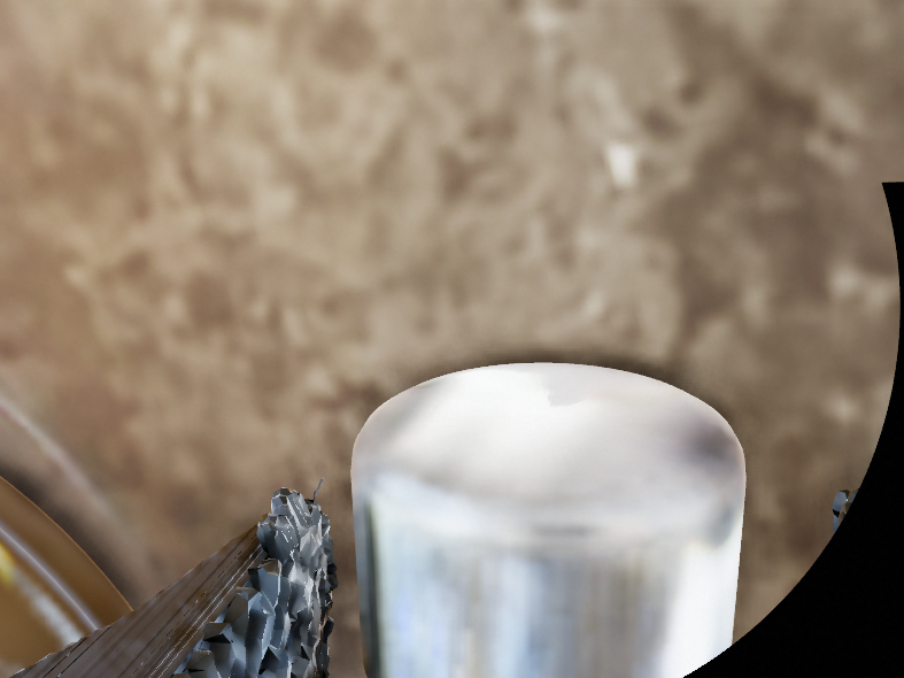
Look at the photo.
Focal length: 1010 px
Operator: Calculate the gripper-frame translation, excluding approach, that aligns the gripper with the spot at pixel column 77, row 317. (in mm) Just the number. Use signs: + is right and up.
Robot: [-59, 17]
Operator: In the gripper's own frame, what's the up/down move from the current aim to the spot at pixel column 724, row 314, in mm? Just the number. Positive means up.
Robot: 24
Operator: Along the line the hand is pointing, how far ahead of the fingertips does the spot at pixel column 724, row 314 lie, in mm? Just the number.
Robot: 9
Operator: Project the fingertip-to-spot at pixel column 77, row 317 vector onto the approach axis: how long is it, in mm? Just the number.
Robot: 23
Operator: My fingers vs the spot at pixel column 724, row 314: how far apart, left to right, in mm? Just the number. Positive means right.
Robot: 15
